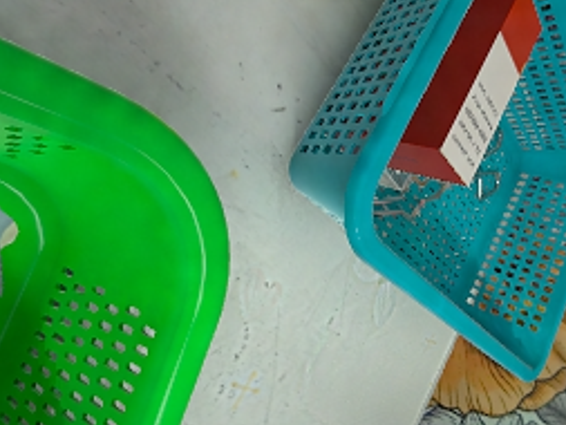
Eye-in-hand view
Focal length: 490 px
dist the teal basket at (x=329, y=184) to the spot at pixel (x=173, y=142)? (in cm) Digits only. 11.4
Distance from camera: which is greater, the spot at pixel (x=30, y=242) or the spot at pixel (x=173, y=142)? spot at pixel (x=30, y=242)
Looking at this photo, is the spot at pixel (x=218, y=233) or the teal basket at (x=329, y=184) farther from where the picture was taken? teal basket at (x=329, y=184)
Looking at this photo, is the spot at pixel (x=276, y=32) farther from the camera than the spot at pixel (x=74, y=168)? Yes
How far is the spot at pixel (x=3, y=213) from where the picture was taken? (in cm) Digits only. 24.1
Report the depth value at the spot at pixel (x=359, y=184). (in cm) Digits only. 22.4
